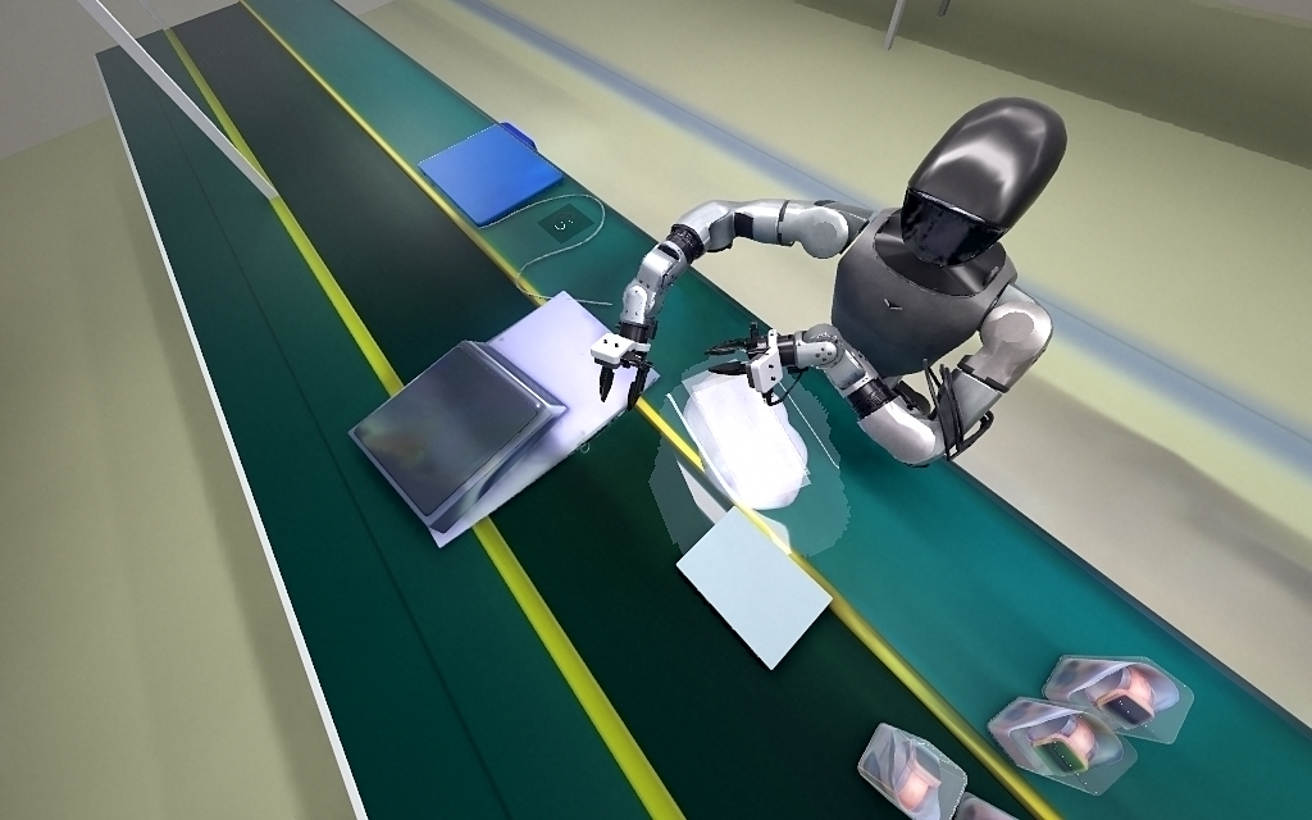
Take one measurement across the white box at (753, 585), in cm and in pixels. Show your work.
Physical size ≈ 14.0 cm
Endpoints: (722, 617), (786, 554)
Size in the image = √((786 - 722)² + (617 - 554)²) = 90 px
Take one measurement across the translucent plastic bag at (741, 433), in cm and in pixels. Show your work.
Physical size ≈ 11.9 cm
Endpoints: (720, 444), (777, 417)
Size in the image = √((777 - 720)² + (444 - 417)²) = 63 px
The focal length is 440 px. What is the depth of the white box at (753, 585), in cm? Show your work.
Distance from the camera = focal length · physical size / size in the image = 440 · 14.0 / 90 = 68.4 cm
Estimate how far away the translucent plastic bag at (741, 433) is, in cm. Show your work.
Distance from the camera = focal length · physical size / size in the image = 440 · 11.9 / 63 = 83.1 cm
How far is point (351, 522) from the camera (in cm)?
80.9
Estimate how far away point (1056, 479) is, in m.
1.465
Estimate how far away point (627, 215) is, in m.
2.312
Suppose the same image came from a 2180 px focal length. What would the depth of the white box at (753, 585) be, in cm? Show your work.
Distance from the camera = focal length · physical size / size in the image = 2180 · 14.0 / 90 = 339.1 cm
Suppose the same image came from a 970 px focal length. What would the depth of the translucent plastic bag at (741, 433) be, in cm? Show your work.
Distance from the camera = focal length · physical size / size in the image = 970 · 11.9 / 63 = 183.2 cm
